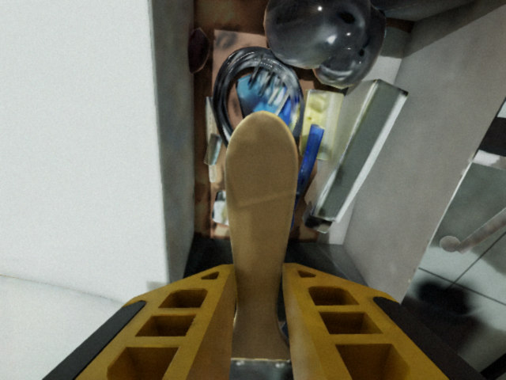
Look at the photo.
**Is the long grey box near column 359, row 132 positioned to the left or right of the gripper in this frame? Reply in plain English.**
Should be right.

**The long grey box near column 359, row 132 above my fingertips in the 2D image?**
Yes.

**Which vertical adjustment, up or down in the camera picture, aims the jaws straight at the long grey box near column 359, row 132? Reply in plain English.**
Up, as the camera sees it.

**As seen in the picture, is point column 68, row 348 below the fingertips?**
Yes.

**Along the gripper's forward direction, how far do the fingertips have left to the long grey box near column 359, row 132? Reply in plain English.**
129 millimetres ahead.

